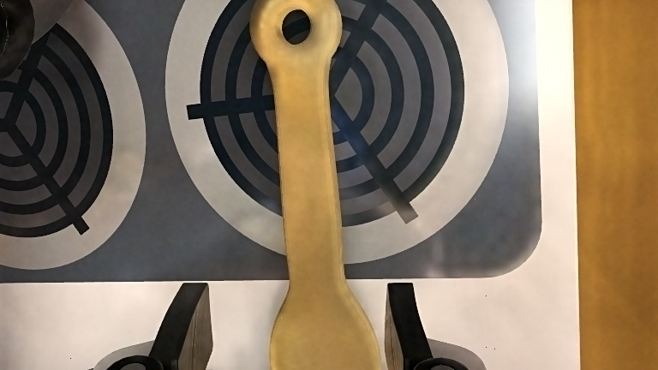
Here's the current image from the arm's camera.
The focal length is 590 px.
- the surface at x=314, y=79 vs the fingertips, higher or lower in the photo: higher
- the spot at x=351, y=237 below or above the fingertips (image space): above
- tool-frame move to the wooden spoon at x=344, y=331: 1.3 cm to the right / 2.5 cm down / 2.9 cm forward
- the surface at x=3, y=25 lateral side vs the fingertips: left
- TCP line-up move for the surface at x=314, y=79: 0.3 cm to the right / 5.9 cm up
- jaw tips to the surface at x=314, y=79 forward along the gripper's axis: 4.1 cm
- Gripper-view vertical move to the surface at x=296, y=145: up
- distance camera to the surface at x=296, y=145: 19.2 cm
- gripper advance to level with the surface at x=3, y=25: 1.6 cm
